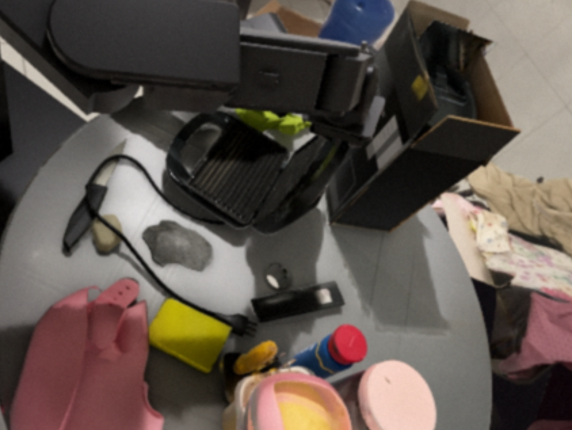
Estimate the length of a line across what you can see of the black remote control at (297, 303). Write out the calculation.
True span: about 4.7 cm
Endpoints: (295, 289), (300, 315)
Span in pixels = sqrt((300 - 295)^2 + (315 - 289)^2) = 26 px
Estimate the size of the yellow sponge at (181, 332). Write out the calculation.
True span: about 11.2 cm
Endpoints: (154, 318), (219, 352)
Span in pixels = sqrt((219 - 154)^2 + (352 - 318)^2) = 73 px
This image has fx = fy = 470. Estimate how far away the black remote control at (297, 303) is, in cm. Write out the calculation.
Depth = focal length * true span / span in pixels = 470 * 4.7 / 26 = 85.0 cm
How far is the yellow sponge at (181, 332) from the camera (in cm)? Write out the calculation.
Depth = focal length * true span / span in pixels = 470 * 11.2 / 73 = 72.1 cm
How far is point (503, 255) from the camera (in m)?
1.23
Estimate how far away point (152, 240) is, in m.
0.78
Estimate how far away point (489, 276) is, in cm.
118.7
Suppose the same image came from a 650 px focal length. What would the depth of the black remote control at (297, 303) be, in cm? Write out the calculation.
Depth = focal length * true span / span in pixels = 650 * 4.7 / 26 = 117.5 cm
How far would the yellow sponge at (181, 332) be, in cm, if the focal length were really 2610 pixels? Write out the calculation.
Depth = focal length * true span / span in pixels = 2610 * 11.2 / 73 = 400.4 cm
